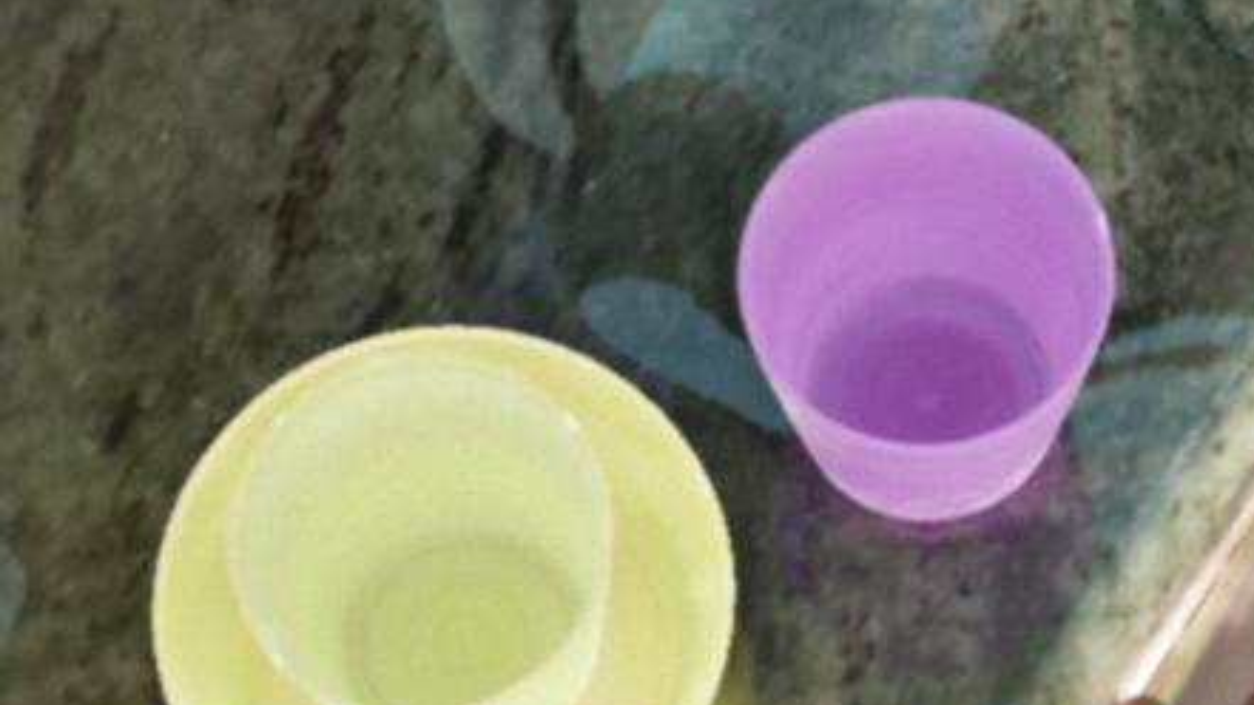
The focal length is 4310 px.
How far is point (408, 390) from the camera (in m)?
0.879
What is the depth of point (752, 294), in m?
0.882
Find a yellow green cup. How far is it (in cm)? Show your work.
Location: (396, 473)
Opposite edges: (264, 435), (597, 656)
Span in the image = √((597 - 264)² + (656 - 435)²) = 400 px
Actual span ≈ 8.0 cm
Depth = focal length · actual span / span in the image = 4310 · 8.0 / 400 = 86.2 cm
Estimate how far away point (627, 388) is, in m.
0.906
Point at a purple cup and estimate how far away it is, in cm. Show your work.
Location: (905, 248)
Opposite edges: (827, 474), (1007, 113)
Span in the image = √((1007 - 827)² + (474 - 113)²) = 403 px
Actual span ≈ 8.6 cm
Depth = focal length · actual span / span in the image = 4310 · 8.6 / 403 = 92.0 cm
